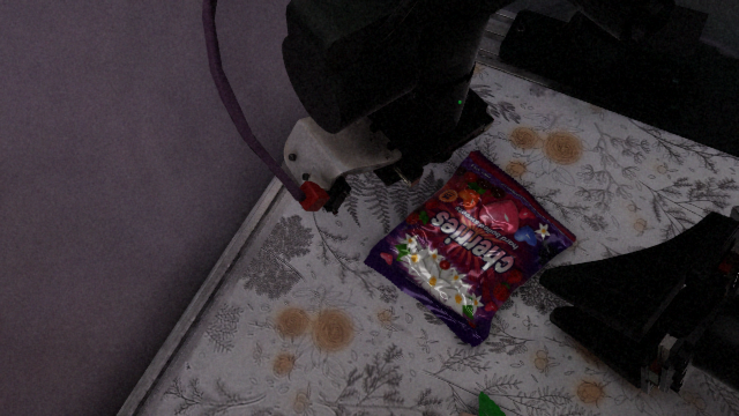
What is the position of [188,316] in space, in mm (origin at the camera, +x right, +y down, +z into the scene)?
(-188, 112, 489)

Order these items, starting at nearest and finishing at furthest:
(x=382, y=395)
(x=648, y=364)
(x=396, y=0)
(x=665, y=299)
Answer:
(x=396, y=0) → (x=665, y=299) → (x=648, y=364) → (x=382, y=395)

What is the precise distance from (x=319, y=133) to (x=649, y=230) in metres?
0.340

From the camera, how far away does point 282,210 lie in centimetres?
52.4

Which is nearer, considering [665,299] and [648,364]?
[665,299]

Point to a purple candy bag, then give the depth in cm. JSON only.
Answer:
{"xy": [473, 254], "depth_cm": 43.5}

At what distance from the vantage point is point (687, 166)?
0.477m

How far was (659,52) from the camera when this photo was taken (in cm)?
51.5

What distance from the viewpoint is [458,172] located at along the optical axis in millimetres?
483

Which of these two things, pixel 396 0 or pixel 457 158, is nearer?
pixel 396 0

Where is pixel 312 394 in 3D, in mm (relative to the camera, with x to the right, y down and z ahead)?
(-53, 171, 433)

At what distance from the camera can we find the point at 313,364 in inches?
17.44

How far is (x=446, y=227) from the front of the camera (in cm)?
45.0

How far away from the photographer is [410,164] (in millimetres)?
333

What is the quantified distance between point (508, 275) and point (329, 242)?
180 mm

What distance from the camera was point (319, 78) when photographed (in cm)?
24.1

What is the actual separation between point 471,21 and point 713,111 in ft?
1.285

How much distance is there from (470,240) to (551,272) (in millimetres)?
99
